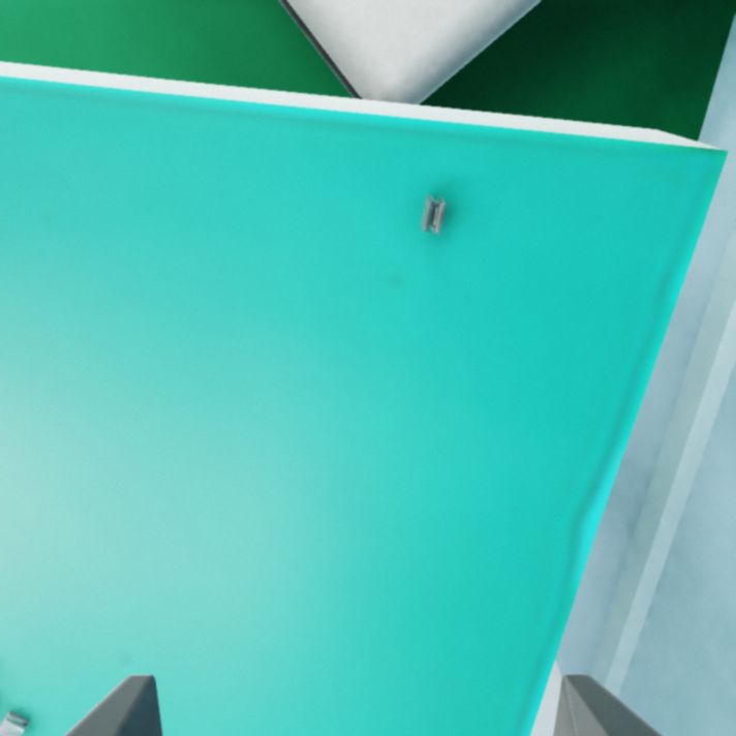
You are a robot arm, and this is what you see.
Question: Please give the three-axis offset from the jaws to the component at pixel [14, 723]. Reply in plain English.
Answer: Estimate: 83 millimetres left, 80 millimetres down and 73 millimetres forward.

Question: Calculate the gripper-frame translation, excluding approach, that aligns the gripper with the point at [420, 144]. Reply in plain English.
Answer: Just 12 millimetres right and 57 millimetres up.

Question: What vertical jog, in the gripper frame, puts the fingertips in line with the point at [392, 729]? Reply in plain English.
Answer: The up/down offset of the point at [392, 729] from the tool axis, in gripper coordinates, is 86 millimetres down.

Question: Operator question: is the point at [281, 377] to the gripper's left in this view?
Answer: yes

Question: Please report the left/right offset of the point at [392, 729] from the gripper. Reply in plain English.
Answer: It's 11 millimetres right.

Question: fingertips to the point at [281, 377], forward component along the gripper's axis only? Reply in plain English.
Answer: Approximately 75 millimetres.

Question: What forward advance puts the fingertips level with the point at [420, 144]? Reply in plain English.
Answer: About 75 millimetres along the axis.

